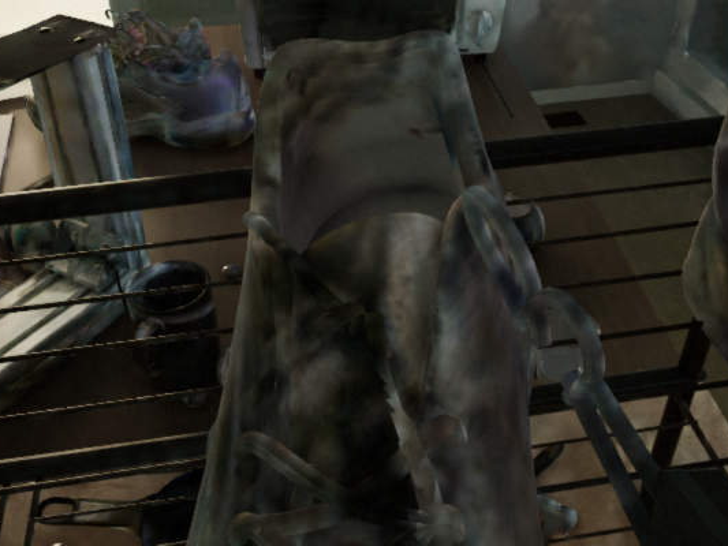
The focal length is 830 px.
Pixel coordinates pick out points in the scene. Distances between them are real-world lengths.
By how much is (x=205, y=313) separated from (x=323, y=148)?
0.431 metres

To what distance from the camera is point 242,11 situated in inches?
44.17

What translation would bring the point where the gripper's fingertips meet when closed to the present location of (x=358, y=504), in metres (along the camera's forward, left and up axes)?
(0.028, -0.006, -0.011)

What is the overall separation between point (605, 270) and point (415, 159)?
1.888 ft

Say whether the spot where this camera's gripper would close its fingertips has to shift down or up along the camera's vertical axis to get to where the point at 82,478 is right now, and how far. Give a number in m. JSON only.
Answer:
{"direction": "down", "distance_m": 0.033}

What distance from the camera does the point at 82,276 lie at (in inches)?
30.36

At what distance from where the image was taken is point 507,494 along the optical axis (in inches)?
6.33

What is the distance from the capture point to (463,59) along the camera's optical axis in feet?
4.009

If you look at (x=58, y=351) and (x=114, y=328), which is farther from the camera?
(x=114, y=328)

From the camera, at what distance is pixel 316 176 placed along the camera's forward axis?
0.280 metres

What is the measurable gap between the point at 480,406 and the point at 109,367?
62.6 cm

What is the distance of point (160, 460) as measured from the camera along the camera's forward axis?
47.6 centimetres

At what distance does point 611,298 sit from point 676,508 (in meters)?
0.721

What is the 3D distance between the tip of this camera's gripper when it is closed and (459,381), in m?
0.053

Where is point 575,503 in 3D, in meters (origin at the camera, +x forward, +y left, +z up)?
(0.608, -0.154, -0.168)

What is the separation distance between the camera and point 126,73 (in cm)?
100.0

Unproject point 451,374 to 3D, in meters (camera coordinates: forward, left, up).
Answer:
(0.160, -0.017, -0.020)

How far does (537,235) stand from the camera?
81.2cm

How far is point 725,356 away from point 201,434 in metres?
0.300

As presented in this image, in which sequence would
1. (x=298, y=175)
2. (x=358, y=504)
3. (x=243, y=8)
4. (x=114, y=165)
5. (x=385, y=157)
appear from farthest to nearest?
(x=243, y=8) → (x=114, y=165) → (x=385, y=157) → (x=298, y=175) → (x=358, y=504)

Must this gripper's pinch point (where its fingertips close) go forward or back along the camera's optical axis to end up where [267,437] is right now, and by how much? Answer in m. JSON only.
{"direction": "forward", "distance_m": 0.040}

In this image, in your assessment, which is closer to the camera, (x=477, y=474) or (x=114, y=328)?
(x=477, y=474)

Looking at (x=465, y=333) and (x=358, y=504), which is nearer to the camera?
(x=358, y=504)

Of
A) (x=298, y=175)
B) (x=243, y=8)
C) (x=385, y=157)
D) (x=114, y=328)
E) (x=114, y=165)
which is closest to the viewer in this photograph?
(x=298, y=175)

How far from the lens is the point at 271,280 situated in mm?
174

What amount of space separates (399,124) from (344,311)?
12.7 centimetres

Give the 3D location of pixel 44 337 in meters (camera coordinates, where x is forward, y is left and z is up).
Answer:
(0.714, 0.276, -0.056)
